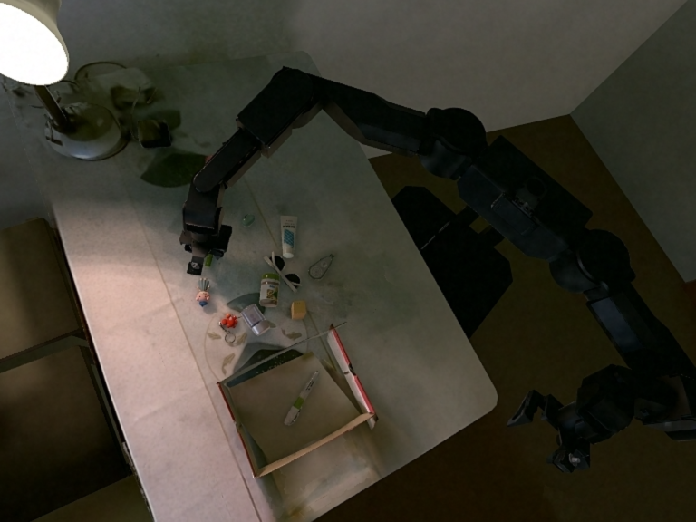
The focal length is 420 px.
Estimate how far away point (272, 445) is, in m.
0.935
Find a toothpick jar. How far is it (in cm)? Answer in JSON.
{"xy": [272, 298], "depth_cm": 99.9}
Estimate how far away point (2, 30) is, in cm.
67.4
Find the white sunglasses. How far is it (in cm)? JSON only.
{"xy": [294, 281], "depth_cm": 106.0}
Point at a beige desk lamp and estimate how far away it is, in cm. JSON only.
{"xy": [25, 30], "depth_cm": 67.7}
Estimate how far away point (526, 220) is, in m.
0.809
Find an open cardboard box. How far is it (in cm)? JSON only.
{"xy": [270, 432], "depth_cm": 94.3}
